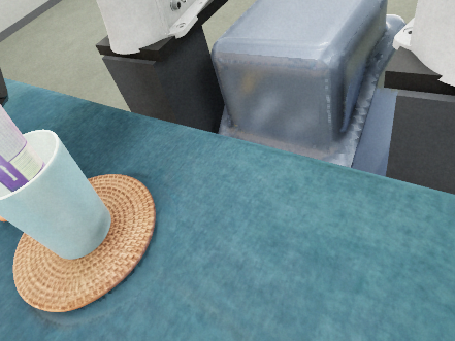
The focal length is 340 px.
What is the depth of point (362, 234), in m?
0.260
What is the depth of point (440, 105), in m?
0.329
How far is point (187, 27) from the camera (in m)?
0.570
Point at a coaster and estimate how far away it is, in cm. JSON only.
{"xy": [127, 212], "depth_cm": 34.5}
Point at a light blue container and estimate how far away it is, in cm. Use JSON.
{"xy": [49, 199], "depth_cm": 26.6}
